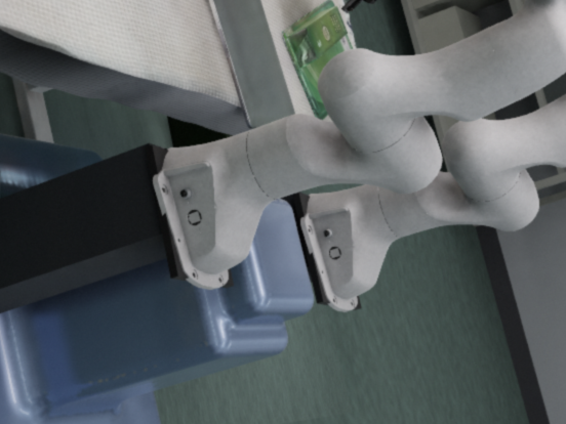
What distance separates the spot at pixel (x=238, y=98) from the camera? about 2.49 metres
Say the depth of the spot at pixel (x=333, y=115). about 2.01 metres
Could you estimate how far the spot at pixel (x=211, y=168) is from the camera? about 2.11 metres
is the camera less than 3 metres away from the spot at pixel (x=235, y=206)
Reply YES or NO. YES
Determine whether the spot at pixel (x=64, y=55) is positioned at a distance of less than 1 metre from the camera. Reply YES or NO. NO
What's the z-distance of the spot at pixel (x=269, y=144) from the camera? about 2.09 metres
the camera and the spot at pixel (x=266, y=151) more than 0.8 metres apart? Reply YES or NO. YES
